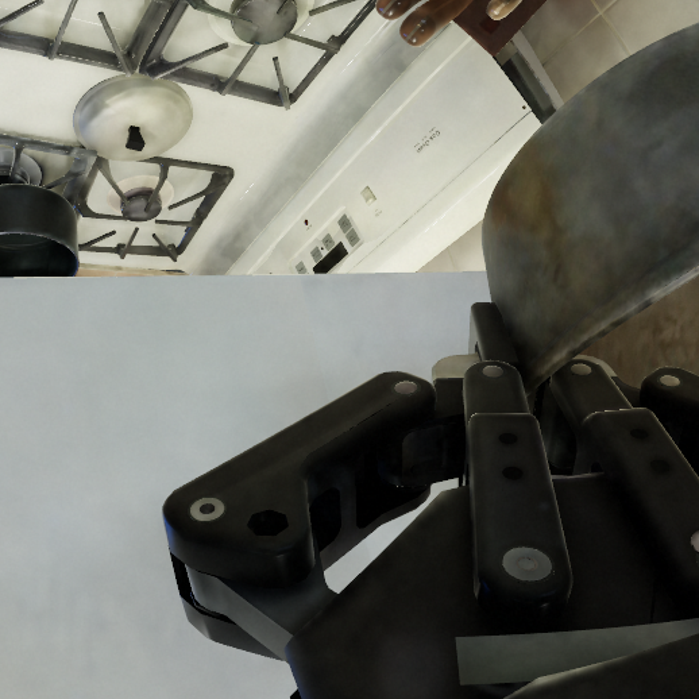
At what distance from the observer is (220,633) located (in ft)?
0.31

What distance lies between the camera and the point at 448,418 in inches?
4.76

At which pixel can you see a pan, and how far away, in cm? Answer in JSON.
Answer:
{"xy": [655, 219], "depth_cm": 10.6}

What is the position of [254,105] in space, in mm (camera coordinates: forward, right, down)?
(806, -133, -327)

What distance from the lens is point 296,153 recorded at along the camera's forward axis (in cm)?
89.3

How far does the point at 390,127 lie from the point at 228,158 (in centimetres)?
31.4

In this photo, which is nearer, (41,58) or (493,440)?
(493,440)

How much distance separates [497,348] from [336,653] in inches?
3.41

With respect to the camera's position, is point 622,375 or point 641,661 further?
point 622,375

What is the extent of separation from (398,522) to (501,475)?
16.8 cm

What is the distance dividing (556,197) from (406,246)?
60.2 centimetres

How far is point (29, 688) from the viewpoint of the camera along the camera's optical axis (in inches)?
6.75

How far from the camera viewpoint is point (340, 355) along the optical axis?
0.889 feet

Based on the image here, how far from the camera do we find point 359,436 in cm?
10.8

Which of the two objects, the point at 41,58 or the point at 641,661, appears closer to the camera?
the point at 641,661

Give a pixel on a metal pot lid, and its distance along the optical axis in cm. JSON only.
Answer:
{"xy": [118, 114], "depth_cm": 72.1}

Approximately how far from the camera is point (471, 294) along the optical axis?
12.38 inches

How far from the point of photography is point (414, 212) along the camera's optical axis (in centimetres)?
70.0

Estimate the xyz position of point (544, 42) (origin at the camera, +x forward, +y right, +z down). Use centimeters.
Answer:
(66.6, 23.2, -36.4)
